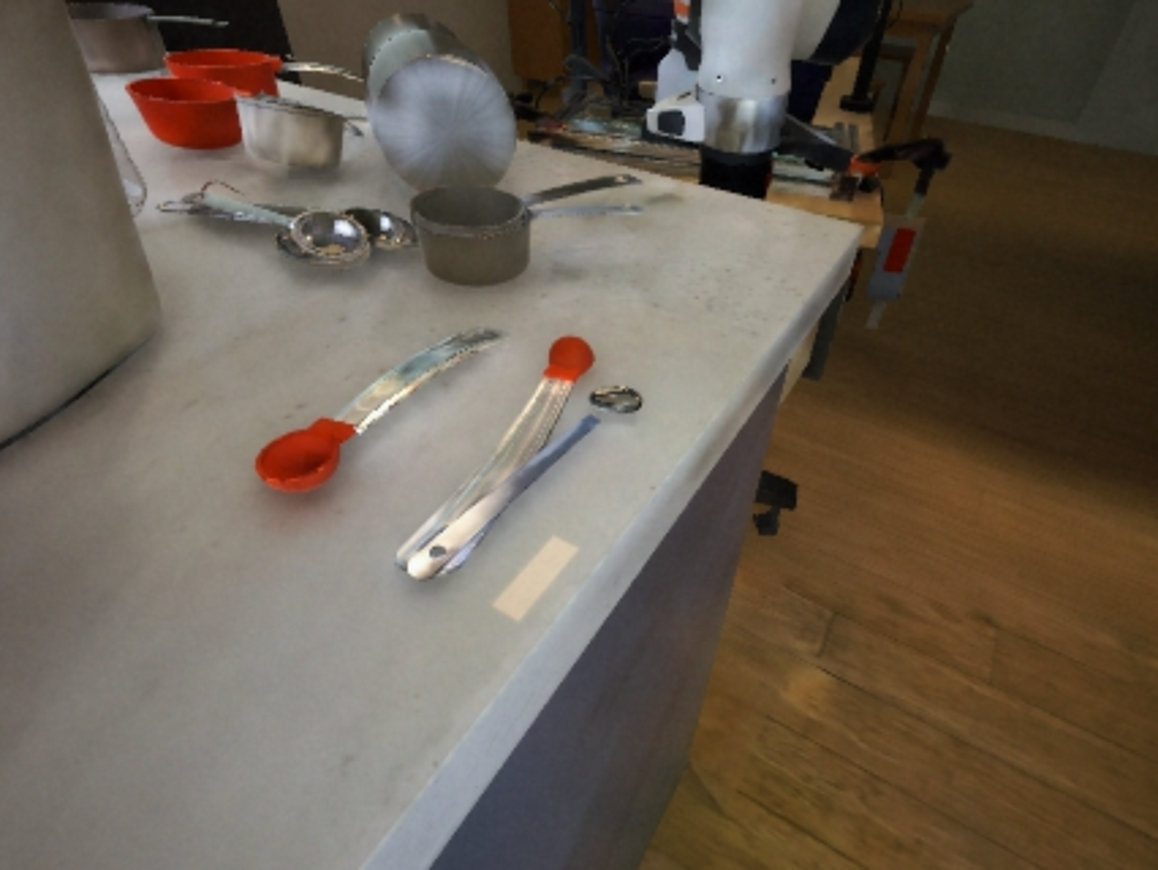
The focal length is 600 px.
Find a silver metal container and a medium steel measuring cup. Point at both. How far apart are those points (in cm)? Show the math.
Silver metal container: at (430, 101), depth ≈ 33.3 cm
Medium steel measuring cup: at (259, 129), depth ≈ 36.6 cm
Gap across the image ≈ 11.6 cm
Depth gap = 36.6 − 33.3 = 3.3 cm
Straight-line distance = √(gap across the image² + depth gap²) = √(11.6² + 3.3²) = 12.1 cm
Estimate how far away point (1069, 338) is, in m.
2.10
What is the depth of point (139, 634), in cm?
15.7
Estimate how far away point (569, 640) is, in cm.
18.2
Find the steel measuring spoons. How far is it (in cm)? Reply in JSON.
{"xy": [316, 232], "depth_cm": 31.4}
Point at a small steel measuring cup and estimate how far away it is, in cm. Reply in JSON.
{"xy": [506, 262], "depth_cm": 29.7}
